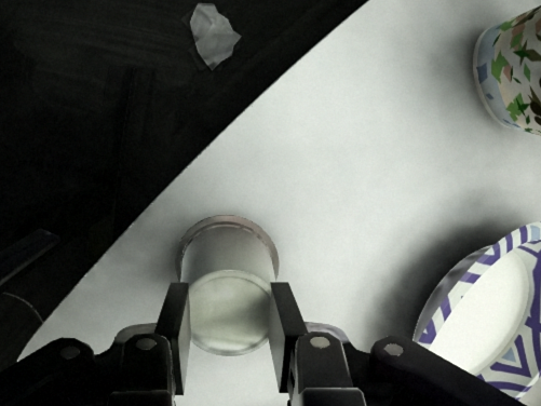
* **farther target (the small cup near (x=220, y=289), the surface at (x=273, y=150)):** the surface at (x=273, y=150)
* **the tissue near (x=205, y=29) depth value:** 73.3 cm
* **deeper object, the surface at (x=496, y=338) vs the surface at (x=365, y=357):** the surface at (x=496, y=338)
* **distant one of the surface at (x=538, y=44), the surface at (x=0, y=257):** the surface at (x=0, y=257)
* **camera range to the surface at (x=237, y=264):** 11.7 cm
